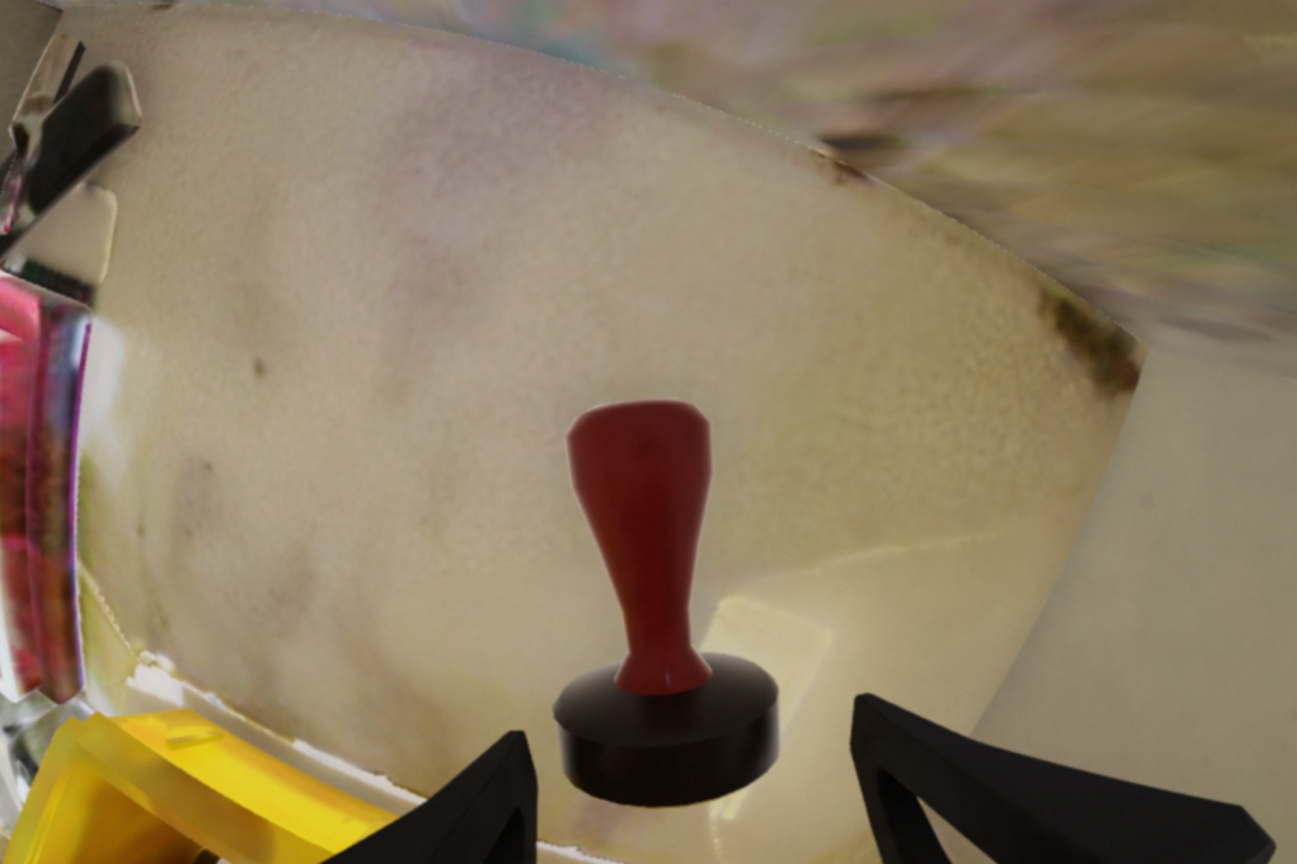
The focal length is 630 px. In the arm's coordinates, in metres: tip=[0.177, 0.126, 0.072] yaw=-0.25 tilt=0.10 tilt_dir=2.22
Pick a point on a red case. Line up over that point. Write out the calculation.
Red case: at (63, 337)
Spot straight below the gripper: (691, 664)
Offset right in the image ≈ -0.159 m
Offset up in the image ≈ 0.098 m
Image right, in the arm's axes = (cos(yaw), sin(yaw)) = (cos(-0.25), sin(-0.25)) = (0.969, -0.247)
Image up, in the arm's axes = (-sin(yaw), cos(yaw)) = (0.247, 0.969)
Move = offset right * image right + offset up * image up = -0.159 * (0.969, -0.247) + 0.098 * (0.247, 0.969) = (-0.130, 0.134) m
Target = tip + move = (0.177, 0.126) + (-0.130, 0.134) = (0.047, 0.260) m
Length of the move = sqrt((-0.130)^2 + 0.134^2) = 0.187 m
Already lined up (within 0.02 m)? 0.187 >= 0.02, so no
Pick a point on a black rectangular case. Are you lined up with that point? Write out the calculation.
Black rectangular case: at (69, 129)
Spot straight below the gripper: (691, 664)
Offset right in the image ≈ -0.156 m
Offset up in the image ≈ 0.156 m
Image right, in the arm's axes = (cos(yaw), sin(yaw)) = (cos(-0.25), sin(-0.25)) = (0.969, -0.247)
Image up, in the arm's axes = (-sin(yaw), cos(yaw)) = (0.247, 0.969)
Move = offset right * image right + offset up * image up = -0.156 * (0.969, -0.247) + 0.156 * (0.247, 0.969) = (-0.113, 0.190) m
Target = tip + move = (0.177, 0.126) + (-0.113, 0.190) = (0.064, 0.316) m
Length of the move = sqrt((-0.113)^2 + 0.190^2) = 0.221 m
Lined up (within 0.02 m)? 0.221 >= 0.02, so no
